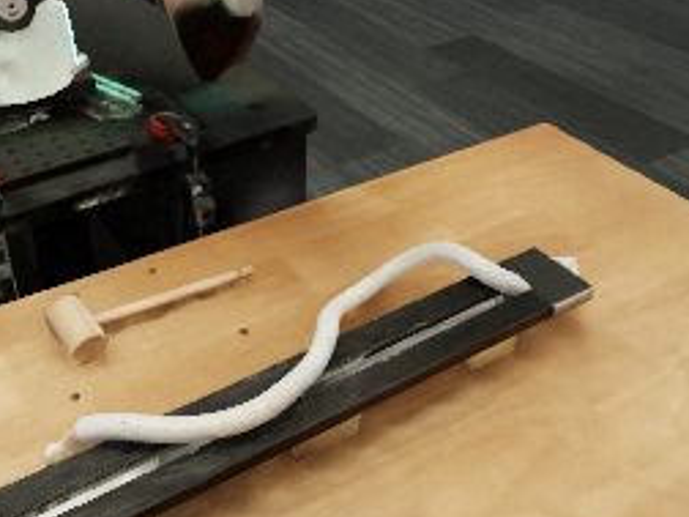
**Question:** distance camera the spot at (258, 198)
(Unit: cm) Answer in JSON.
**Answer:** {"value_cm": 107.5}

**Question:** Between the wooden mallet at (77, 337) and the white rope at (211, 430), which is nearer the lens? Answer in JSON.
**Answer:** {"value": "white rope"}

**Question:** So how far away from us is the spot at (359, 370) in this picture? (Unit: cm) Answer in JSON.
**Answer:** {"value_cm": 63.6}

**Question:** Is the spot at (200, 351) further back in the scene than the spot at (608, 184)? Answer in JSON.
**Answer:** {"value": false}

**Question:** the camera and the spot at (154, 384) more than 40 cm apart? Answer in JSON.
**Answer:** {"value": true}

